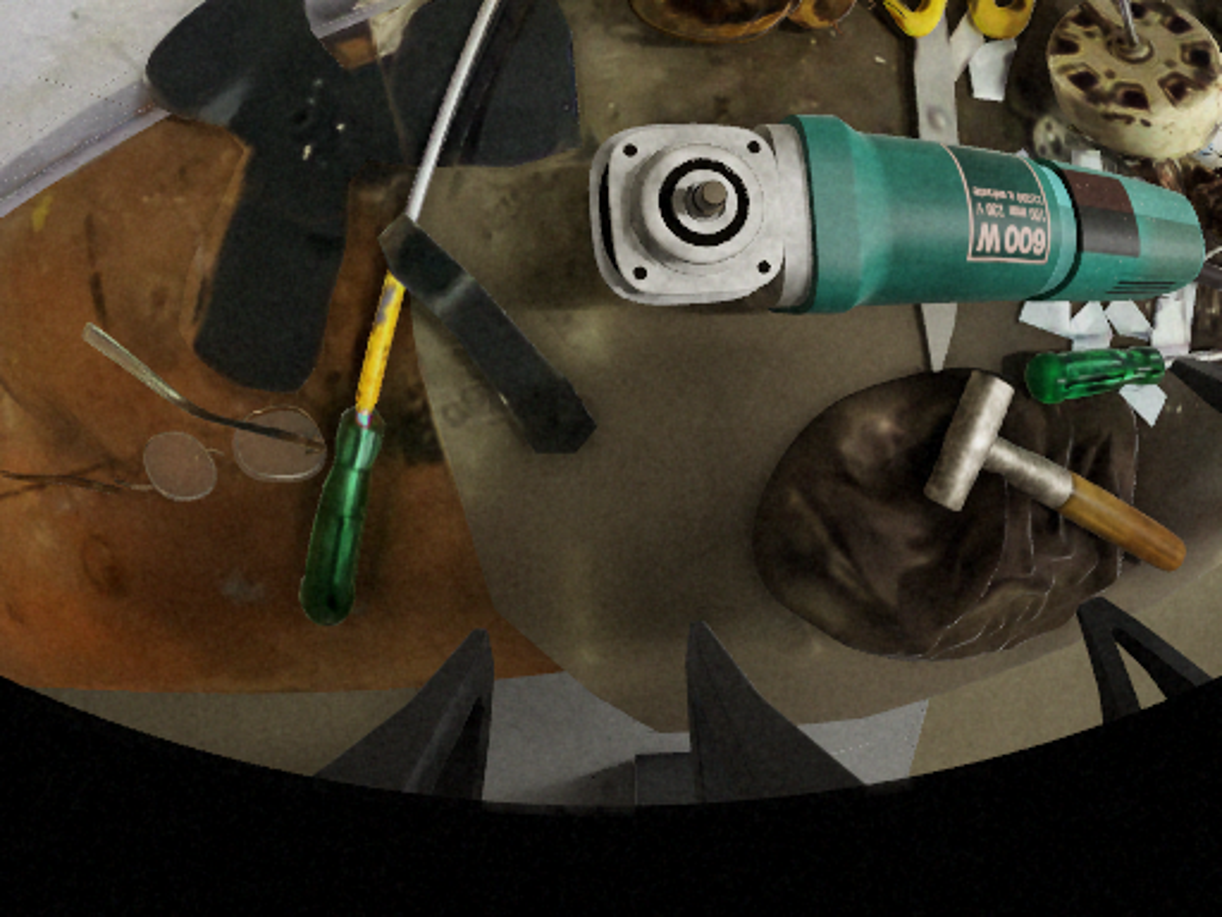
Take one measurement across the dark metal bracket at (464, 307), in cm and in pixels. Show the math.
True size ≈ 12.9 cm
Edges: (394, 221), (579, 448)
Size in the image = sqrt((579 - 394)^2 + (448 - 221)^2) = 293 px
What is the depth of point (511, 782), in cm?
59.3
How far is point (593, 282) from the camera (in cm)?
27.0
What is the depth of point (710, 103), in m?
0.250
